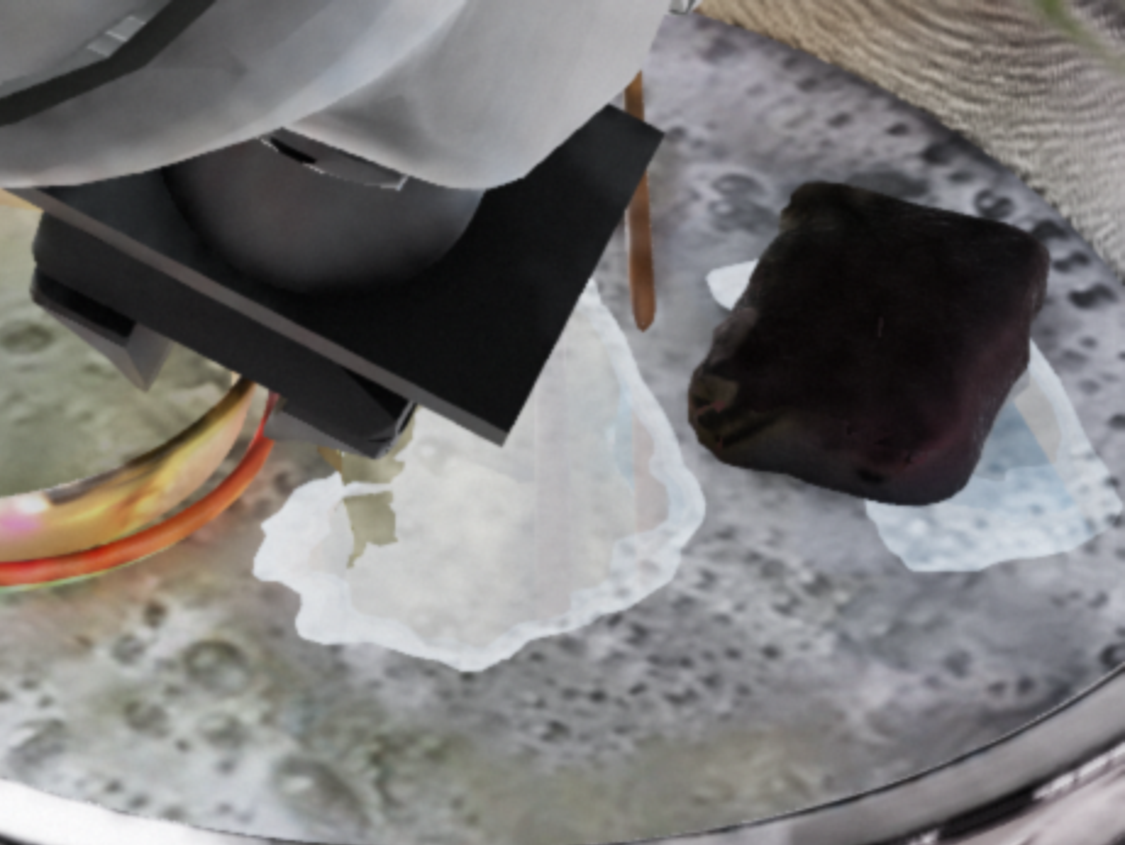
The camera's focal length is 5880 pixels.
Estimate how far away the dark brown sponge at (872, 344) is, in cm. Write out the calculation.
Real span ~ 5.4 cm
Opposite edges: (732, 310), (1014, 380)
Span in the image = sqrt((1014 - 732)**2 + (380 - 310)**2) = 291 px
Depth = focal length * real span / span in the image = 5880 * 5.4 / 291 = 109.1 cm
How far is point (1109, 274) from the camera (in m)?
1.131
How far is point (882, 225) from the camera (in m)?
1.121
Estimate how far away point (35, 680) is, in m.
1.046
